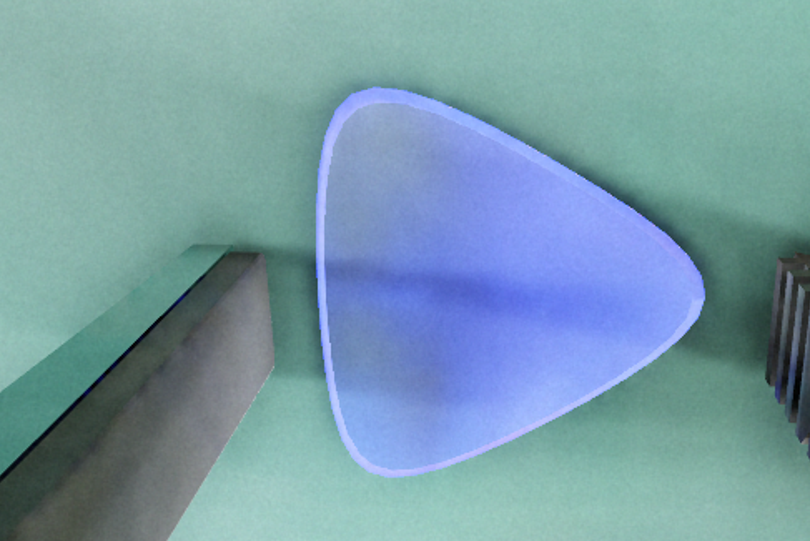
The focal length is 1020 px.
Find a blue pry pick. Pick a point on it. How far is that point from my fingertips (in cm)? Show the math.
Where the fingertips would meet: pixel (524, 310), depth: about 9.7 cm
Blue pry pick: pixel (508, 338), depth: about 9.5 cm
Forward = object depth - fingertip depth = 9.5 - 9.7 = -0.2 cm
Right of the fingertips: about -0.2 cm
Down from the fingertips: about 0.3 cm
Distance = sqrt(forward^2 + right^2 + down^2) = sqrt((-0.2)^2 + (-0.2)^2 + 0.3^2) = 0.4 cm
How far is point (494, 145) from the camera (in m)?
0.089
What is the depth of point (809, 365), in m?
0.083
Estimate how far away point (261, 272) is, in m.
0.093
